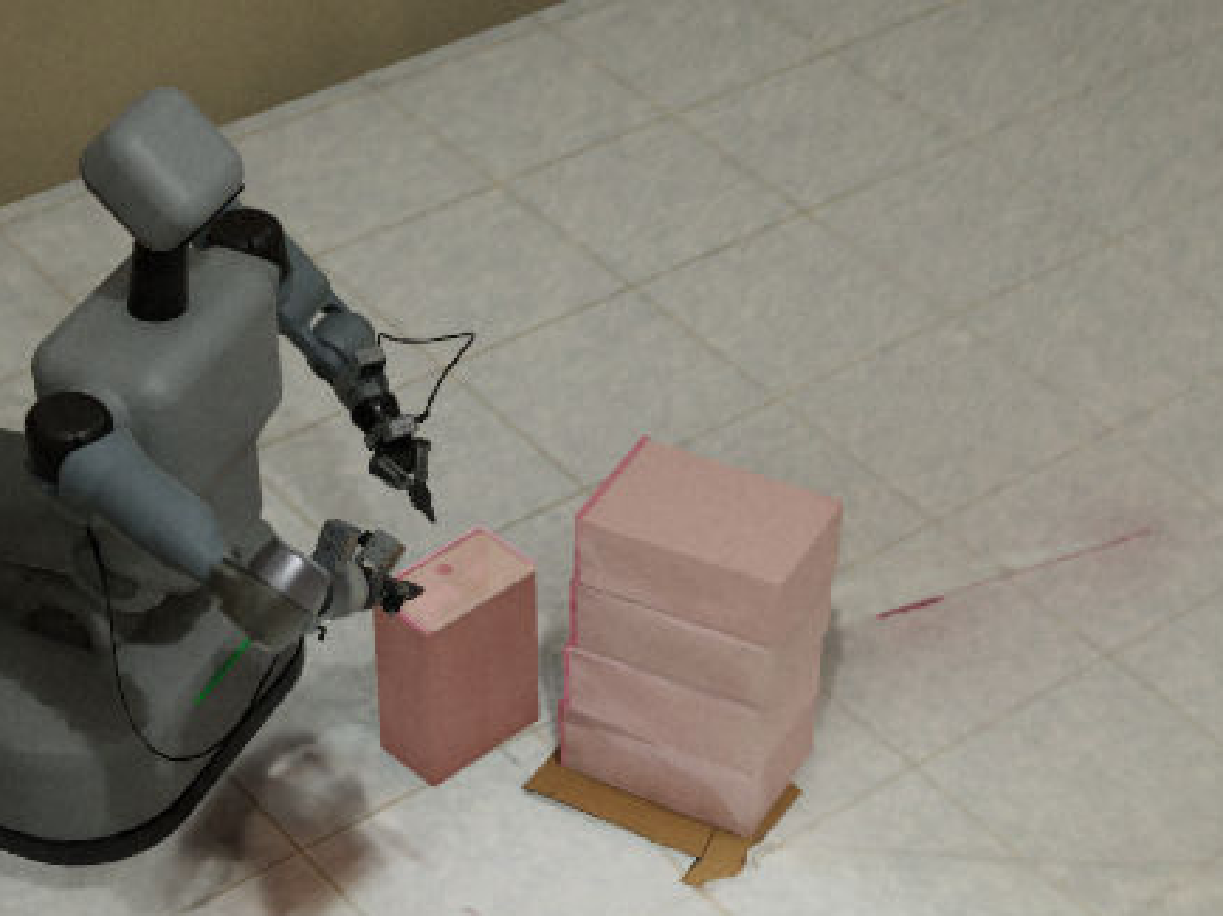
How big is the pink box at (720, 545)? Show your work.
True size ≈ 33.5 cm
Edge pixels: (586, 502), (825, 580)
Size in pixels = √((825 − 586)² + (580 − 502)²) = 251 px
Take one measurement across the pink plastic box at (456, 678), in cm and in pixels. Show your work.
True size ≈ 33.4 cm
Edge pixels: (454, 541), (458, 772)
Size in pixels = √((458 − 454)² + (772 − 541)²) = 231 px
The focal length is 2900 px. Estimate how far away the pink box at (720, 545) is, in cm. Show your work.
Distance from the camera = focal length × true size / size in pixels = 2900 × 33.5 / 251 = 387.1 cm
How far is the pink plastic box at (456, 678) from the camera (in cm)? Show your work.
Distance from the camera = focal length × true size / size in pixels = 2900 × 33.4 / 231 = 419.3 cm
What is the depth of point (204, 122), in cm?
337.5
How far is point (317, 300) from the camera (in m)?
4.051
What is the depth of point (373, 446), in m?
4.036
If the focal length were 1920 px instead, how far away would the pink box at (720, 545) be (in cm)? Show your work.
Distance from the camera = focal length × true size / size in pixels = 1920 × 33.5 / 251 = 256.3 cm
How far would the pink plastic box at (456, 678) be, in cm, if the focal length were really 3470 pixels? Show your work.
Distance from the camera = focal length × true size / size in pixels = 3470 × 33.4 / 231 = 501.7 cm
